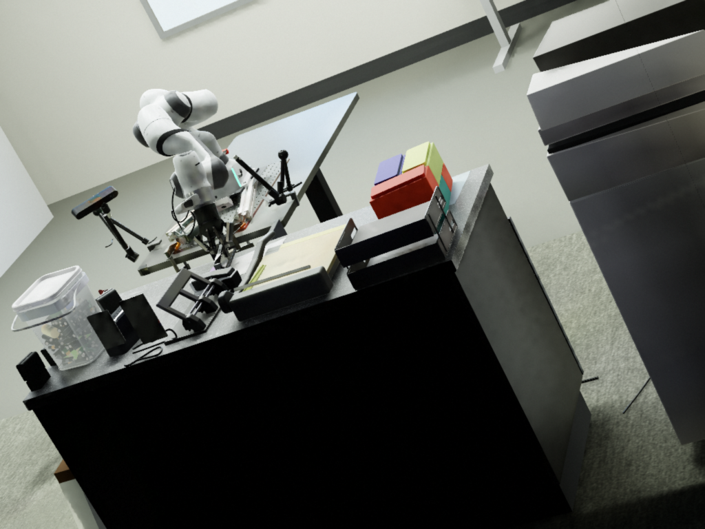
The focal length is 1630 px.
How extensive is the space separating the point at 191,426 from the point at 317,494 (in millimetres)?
422

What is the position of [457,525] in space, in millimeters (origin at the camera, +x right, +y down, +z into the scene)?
(305, 758, 4717)

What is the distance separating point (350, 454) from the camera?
468.6 cm

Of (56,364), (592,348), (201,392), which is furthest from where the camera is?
(592,348)

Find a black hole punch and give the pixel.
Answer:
[207, 310]

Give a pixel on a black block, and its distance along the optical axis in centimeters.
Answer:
(31, 359), 489.4 centimeters

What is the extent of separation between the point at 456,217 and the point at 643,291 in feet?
1.849

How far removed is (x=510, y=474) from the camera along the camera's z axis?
15.050ft

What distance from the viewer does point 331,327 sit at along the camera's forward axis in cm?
449.6

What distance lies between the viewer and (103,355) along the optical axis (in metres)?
4.905

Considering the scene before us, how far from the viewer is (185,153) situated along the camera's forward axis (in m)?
5.062

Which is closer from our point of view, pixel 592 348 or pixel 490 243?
pixel 490 243

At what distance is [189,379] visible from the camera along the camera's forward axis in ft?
15.403

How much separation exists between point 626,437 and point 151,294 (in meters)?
1.565

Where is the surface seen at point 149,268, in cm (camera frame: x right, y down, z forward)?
(-71.5, 1.3, 573.1)

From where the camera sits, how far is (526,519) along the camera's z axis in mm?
4649

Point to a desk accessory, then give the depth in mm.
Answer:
(432, 248), 4315 mm

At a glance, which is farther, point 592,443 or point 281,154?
point 281,154

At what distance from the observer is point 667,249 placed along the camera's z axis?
430.1 cm

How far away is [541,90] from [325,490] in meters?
1.371
